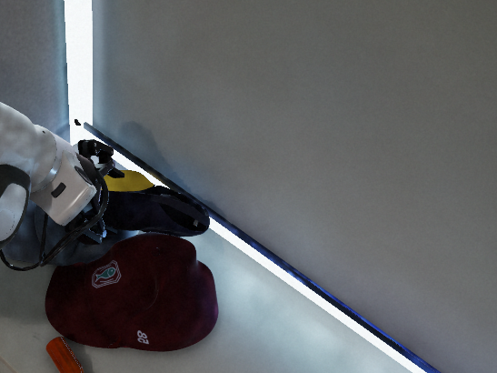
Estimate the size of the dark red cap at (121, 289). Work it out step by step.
Actual span ≈ 27.3 cm
Endpoints: (49, 285), (217, 295)
Span in the image = √((217 − 49)² + (295 − 285)²) = 168 px
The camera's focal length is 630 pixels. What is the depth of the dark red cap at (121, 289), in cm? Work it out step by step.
Distance from the camera = focal length × actual span ÷ span in the image = 630 × 27.3 ÷ 168 = 102.4 cm
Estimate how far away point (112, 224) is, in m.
1.024
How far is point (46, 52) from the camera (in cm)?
107.1
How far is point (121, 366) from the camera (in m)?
0.928
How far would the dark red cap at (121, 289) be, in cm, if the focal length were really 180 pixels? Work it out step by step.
Distance from the camera = focal length × actual span ÷ span in the image = 180 × 27.3 ÷ 168 = 29.2 cm
